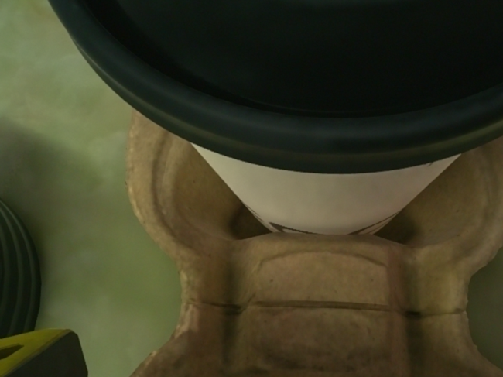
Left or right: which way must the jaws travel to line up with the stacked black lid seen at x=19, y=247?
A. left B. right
A

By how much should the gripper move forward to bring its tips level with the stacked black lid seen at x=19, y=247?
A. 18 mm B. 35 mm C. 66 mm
C

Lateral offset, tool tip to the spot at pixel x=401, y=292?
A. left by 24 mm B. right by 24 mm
B

